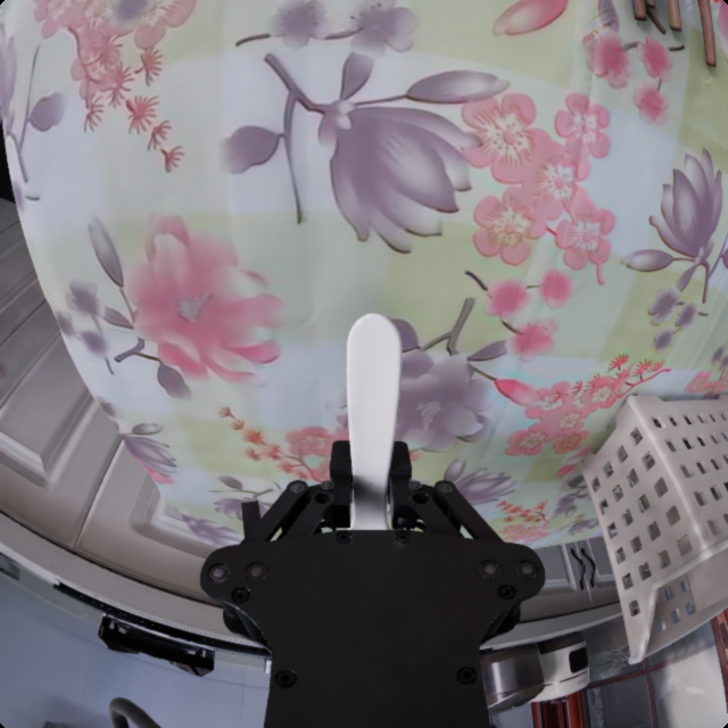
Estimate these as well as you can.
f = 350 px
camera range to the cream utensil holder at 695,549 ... 99 mm.
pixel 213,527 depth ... 301 mm.
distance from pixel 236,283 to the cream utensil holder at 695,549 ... 249 mm.
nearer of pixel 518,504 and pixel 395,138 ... Pixel 395,138.
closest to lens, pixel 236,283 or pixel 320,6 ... Pixel 320,6.
